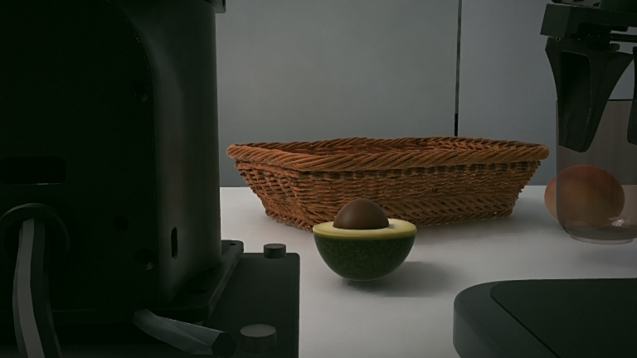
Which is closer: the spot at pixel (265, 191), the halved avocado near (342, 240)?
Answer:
the halved avocado near (342, 240)
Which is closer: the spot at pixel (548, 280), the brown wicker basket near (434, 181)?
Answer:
the spot at pixel (548, 280)
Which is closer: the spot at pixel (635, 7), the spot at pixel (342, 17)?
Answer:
the spot at pixel (635, 7)
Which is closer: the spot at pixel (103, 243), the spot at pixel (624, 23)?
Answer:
the spot at pixel (103, 243)
